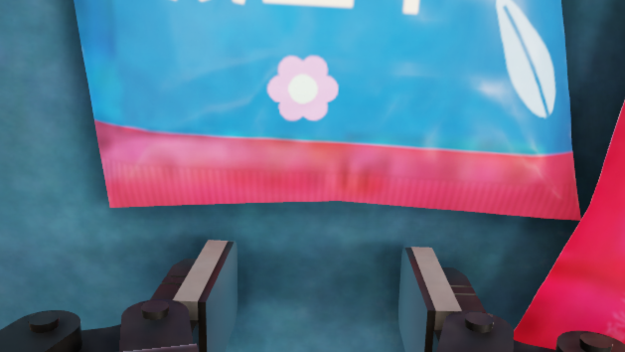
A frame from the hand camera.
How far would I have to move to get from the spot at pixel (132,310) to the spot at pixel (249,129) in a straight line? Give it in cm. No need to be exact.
About 5 cm.
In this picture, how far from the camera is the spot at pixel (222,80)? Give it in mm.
About 136 mm.
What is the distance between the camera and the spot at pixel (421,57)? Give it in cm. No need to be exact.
About 13 cm.
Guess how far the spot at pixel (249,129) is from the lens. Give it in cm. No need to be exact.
About 14 cm.
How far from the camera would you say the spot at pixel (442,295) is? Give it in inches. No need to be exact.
About 5 in.
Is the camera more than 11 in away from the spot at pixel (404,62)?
No.
